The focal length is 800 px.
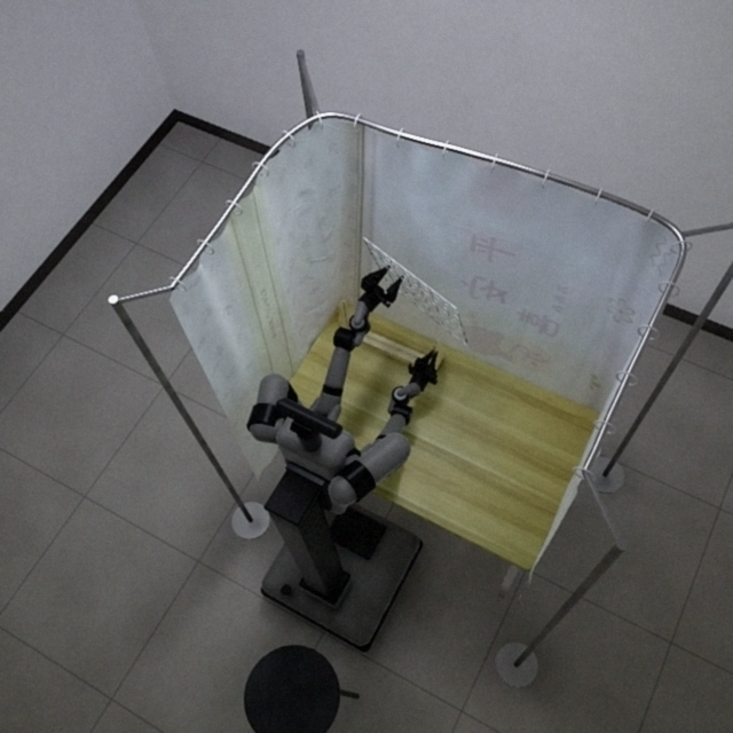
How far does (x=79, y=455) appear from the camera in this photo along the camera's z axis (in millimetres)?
3565

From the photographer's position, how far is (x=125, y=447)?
357.1 cm

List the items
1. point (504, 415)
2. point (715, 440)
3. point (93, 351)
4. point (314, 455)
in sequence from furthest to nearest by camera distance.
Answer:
point (93, 351)
point (715, 440)
point (504, 415)
point (314, 455)

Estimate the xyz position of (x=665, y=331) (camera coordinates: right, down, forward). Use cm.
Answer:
(138.1, -16.1, 369.7)

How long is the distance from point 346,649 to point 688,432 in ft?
5.640

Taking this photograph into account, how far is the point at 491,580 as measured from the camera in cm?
322.0

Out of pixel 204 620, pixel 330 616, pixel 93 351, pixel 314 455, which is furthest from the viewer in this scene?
pixel 93 351

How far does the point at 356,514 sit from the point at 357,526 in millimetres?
47

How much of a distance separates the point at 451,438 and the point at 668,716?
1.357 meters

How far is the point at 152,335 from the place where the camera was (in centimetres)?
383.2

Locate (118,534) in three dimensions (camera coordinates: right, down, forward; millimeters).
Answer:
(-1048, 709, 3388)

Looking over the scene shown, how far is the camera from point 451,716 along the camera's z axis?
299.8cm

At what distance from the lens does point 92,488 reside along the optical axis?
11.448 ft

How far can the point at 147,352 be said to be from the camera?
2.039 m

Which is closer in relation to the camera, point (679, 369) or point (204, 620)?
point (204, 620)

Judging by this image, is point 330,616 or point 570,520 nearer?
point 330,616

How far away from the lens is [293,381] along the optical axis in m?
2.847

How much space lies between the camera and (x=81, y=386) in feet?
12.217

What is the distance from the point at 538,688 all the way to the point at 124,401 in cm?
215.5

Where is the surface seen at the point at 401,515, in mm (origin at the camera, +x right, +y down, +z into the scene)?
(146, 627, 3361)

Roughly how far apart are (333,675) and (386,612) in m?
0.480

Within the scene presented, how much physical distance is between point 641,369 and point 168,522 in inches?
86.22

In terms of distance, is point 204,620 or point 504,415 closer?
point 504,415
